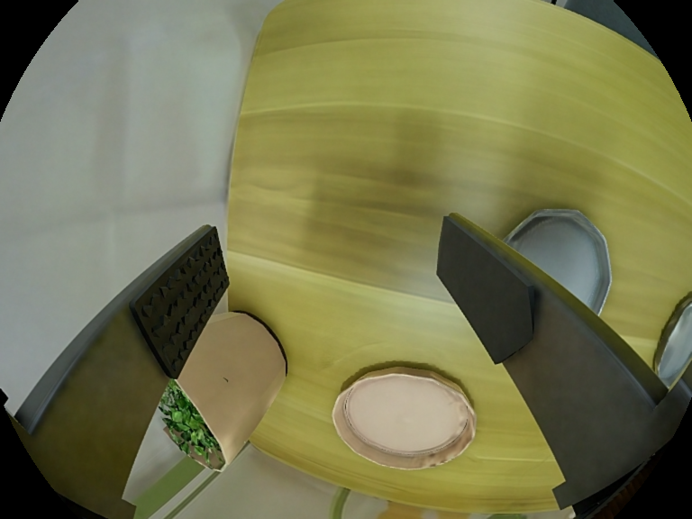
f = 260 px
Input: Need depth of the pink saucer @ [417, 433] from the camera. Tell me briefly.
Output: 21.2 cm or so.
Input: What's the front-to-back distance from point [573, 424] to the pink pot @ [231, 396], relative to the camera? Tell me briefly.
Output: Something like 13.0 cm.
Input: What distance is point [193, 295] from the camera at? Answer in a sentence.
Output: It's 6.7 cm away.
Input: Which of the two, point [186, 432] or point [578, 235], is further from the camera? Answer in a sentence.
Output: Point [186, 432] is further.
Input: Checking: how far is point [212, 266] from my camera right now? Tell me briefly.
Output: Around 7.9 cm.
